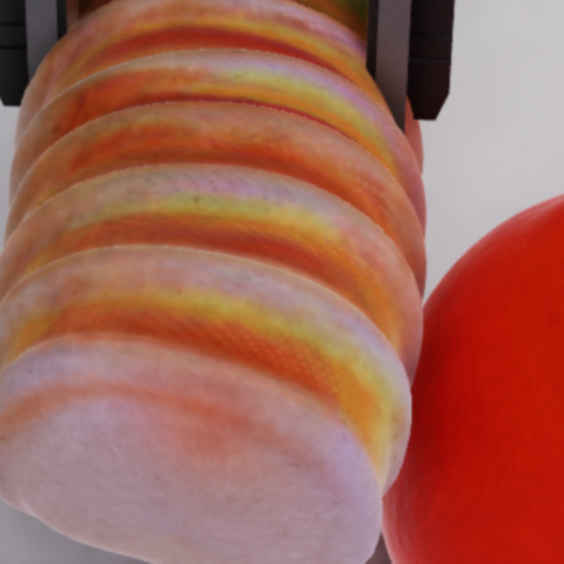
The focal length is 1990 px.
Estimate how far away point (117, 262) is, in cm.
26.2
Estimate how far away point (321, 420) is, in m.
0.25
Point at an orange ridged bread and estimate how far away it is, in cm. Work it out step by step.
Pixel: (169, 218)
Opposite edges: (8, 188), (423, 240)
Size in pixels = √((423 − 8)² + (240 − 188)²) = 418 px
True size ≈ 6.2 cm
Depth = focal length × true size ÷ size in pixels = 1990 × 6.2 ÷ 418 = 29.5 cm
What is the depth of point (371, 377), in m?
0.26
